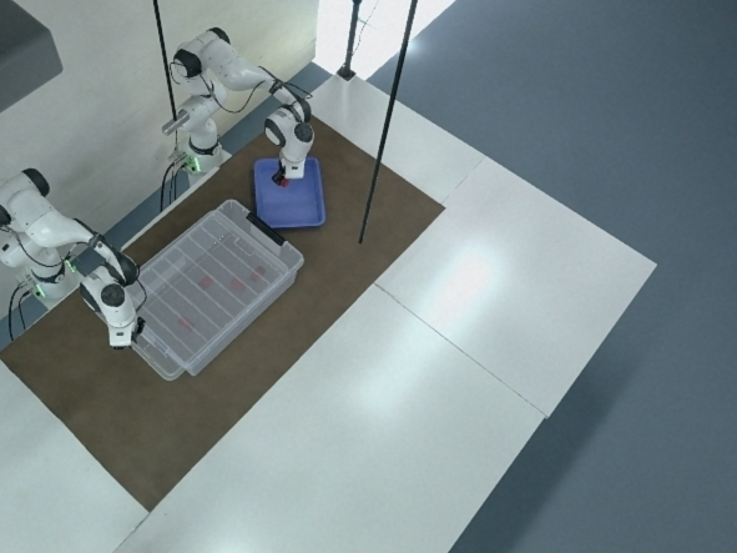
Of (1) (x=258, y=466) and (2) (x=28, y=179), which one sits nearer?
(2) (x=28, y=179)

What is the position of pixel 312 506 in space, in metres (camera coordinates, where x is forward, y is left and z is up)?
(2.260, 0.184, -0.737)

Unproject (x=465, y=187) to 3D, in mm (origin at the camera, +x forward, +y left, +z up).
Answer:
(2936, -391, 365)

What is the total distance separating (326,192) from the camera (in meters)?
2.843

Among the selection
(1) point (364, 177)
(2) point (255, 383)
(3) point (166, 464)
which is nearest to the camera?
(3) point (166, 464)

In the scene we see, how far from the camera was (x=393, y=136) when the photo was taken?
3028 millimetres

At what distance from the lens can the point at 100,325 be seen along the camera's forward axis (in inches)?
96.30

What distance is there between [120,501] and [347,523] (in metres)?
0.731

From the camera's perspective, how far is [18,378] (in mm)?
2313

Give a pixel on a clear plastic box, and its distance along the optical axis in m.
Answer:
[231, 206], 2.586 m

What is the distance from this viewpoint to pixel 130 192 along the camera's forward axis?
11.280 feet

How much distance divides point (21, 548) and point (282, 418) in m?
0.914

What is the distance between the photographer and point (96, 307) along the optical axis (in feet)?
6.401

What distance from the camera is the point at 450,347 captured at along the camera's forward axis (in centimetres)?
259.1

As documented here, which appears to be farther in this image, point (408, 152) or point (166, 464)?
point (408, 152)

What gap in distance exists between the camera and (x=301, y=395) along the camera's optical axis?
7.970ft

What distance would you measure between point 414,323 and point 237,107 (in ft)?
6.112

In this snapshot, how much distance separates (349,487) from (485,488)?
444mm
